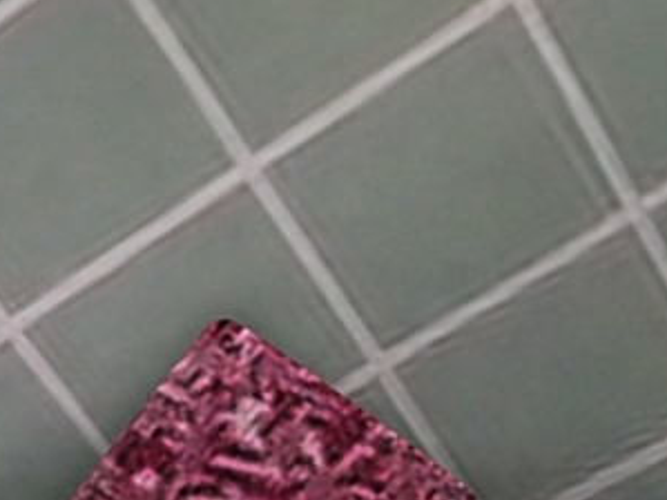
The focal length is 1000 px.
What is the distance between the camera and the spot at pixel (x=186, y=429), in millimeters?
161
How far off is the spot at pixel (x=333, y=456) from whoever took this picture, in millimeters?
165
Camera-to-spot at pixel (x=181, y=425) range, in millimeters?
161
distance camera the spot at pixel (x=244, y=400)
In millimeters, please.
160
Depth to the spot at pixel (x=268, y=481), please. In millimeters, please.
165
